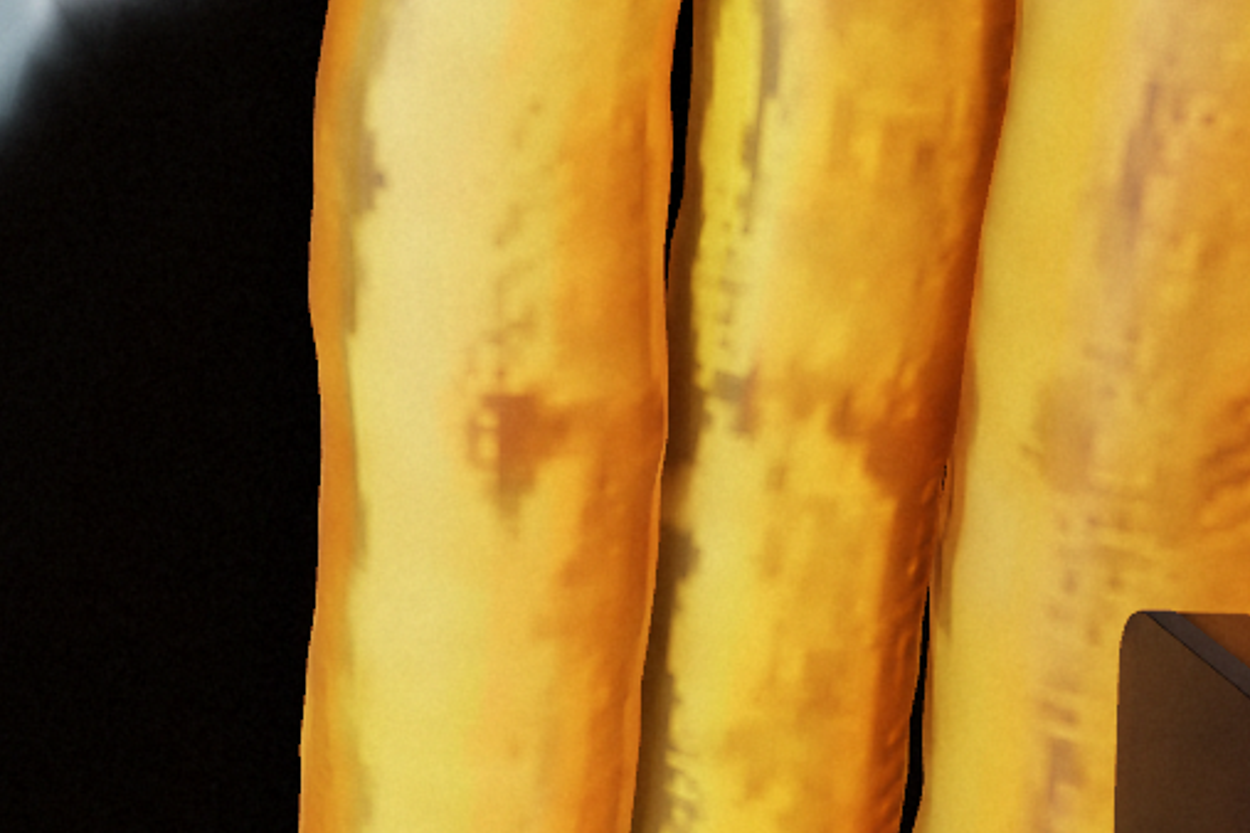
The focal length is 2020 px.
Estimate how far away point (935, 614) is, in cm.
21.0
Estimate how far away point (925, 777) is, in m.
0.217
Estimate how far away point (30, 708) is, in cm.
22.2
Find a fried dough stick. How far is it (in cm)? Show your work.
Pixel: (610, 696)
Edges: (313, 186), (981, 227)
Span in pixels = √((981 − 313)² + (227 − 186)²) = 669 px
Physical span ≈ 6.3 cm
Depth = focal length × physical span ÷ span in pixels = 2020 × 6.3 ÷ 669 = 19.0 cm
